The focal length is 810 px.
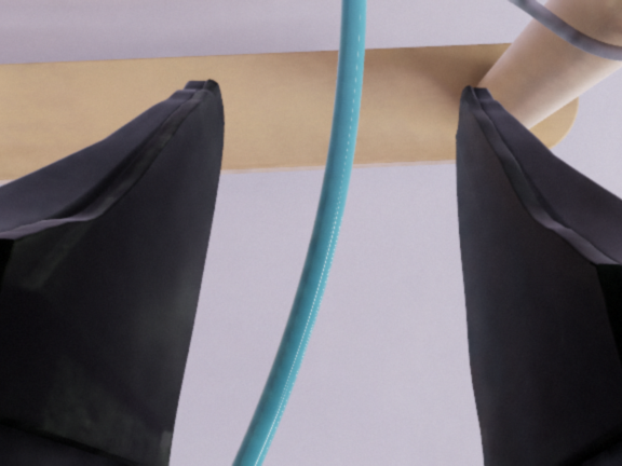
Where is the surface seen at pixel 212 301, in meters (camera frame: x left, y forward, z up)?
(0.058, 0.483, -0.040)

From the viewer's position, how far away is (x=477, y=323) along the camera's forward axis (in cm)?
12.4

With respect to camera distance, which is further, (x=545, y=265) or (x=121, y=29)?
(x=121, y=29)

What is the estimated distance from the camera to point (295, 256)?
468 millimetres

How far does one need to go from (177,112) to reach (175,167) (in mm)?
10

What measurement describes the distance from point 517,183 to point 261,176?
0.350 m

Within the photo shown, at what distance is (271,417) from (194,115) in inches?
2.64

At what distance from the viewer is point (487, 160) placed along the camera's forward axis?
112 millimetres

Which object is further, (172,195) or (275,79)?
(275,79)

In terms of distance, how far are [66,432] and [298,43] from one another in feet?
1.123

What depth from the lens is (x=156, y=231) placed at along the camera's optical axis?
4.32 inches

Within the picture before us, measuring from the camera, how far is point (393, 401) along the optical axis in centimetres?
52.6

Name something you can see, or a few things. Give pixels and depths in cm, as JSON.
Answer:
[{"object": "blue hanger", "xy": [306, 296], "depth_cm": 16.6}]

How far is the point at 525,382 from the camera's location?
0.091 meters

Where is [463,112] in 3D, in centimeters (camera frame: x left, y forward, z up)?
(-2.6, 13.6, 2.0)

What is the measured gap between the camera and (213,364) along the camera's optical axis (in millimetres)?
508

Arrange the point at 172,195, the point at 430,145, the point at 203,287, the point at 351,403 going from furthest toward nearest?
the point at 351,403 > the point at 203,287 > the point at 430,145 > the point at 172,195

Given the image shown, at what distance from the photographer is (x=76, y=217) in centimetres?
8.5
